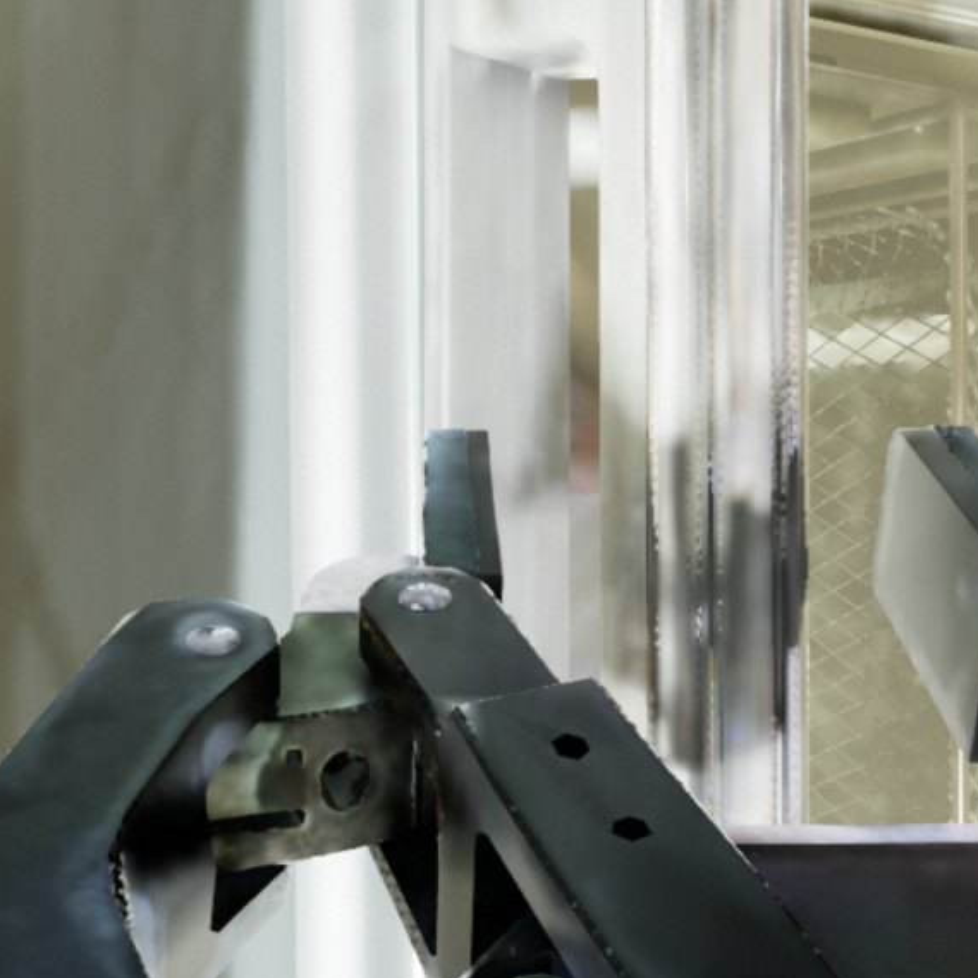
Q: lateral offset of the surface at x=507, y=446 from the end effector's fingertips. Use centimetres. Number only. Positive means right.
-1.8
Q: lateral offset of the surface at x=377, y=121 from the end effector's fingertips. Use centimetres. Number only. Count right as positive.
-3.7
how much further forward from the fingertips to the surface at x=507, y=446
Use centimetres. Number only.
3.2
Where along the depth axis is the surface at x=377, y=121, counting from the camera (centimetres)? Number only.
20.6
